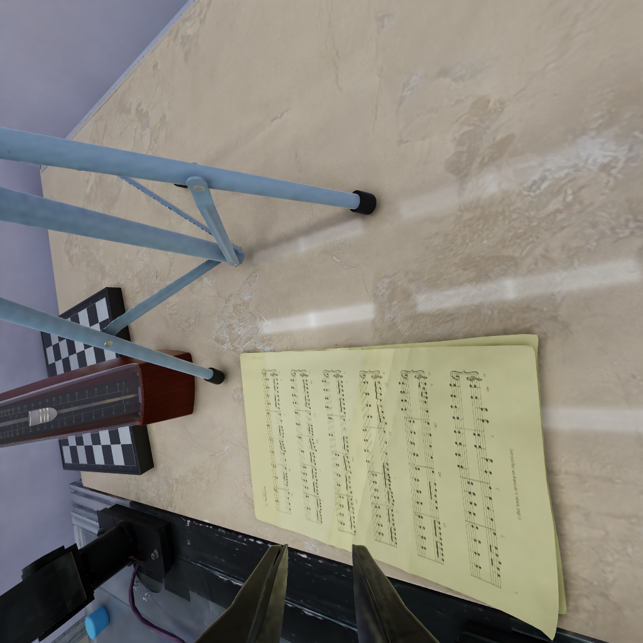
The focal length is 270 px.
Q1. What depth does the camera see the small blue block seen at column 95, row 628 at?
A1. 20.9 in

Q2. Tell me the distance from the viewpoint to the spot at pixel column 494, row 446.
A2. 8.3 in

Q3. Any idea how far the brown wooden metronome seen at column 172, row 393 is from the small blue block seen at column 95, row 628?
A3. 23.0 in

